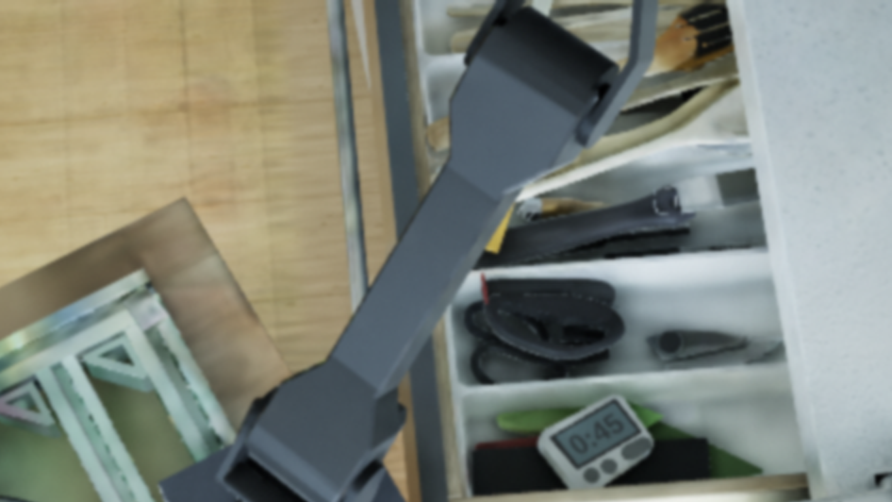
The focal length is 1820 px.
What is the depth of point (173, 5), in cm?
237.1
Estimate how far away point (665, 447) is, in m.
1.356
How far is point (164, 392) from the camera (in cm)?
138.0
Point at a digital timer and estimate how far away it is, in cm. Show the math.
Location: (590, 458)
Edges: (555, 470), (636, 416)
Apparent span = sqrt((636 - 555)^2 + (470 - 416)^2) = 97 px
Actual span ≈ 7.3 cm
Depth = focal length * actual span / apparent span = 1820 * 7.3 / 97 = 137.0 cm
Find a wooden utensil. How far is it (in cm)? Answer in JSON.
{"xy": [724, 64], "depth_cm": 141.3}
